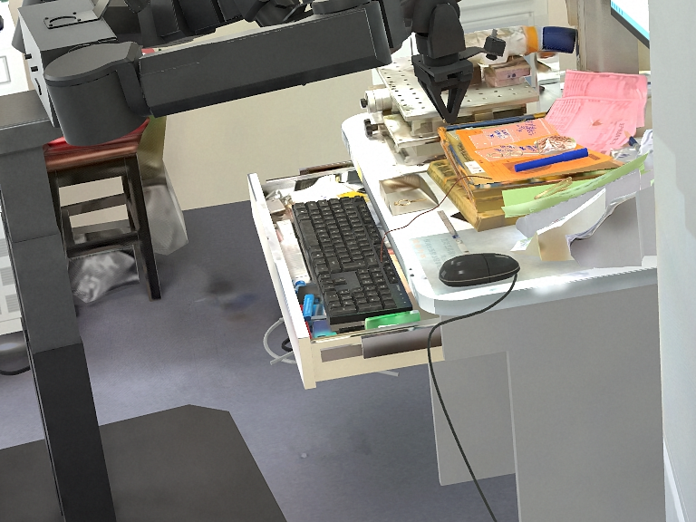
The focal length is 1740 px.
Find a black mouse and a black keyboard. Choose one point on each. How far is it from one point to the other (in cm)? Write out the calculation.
Black mouse: at (475, 266), depth ≈ 235.1 cm
Black keyboard: at (341, 256), depth ≈ 261.3 cm
Offset in the image plane ≈ 18.3 cm
Depth offset = 261.3 - 235.1 = 26.2 cm
Total distance = √(offset in the image plane² + depth offset²) = √(18.3² + 26.2²) = 32.0 cm
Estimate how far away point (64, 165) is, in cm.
401.0
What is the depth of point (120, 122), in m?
2.39
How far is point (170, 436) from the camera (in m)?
3.11
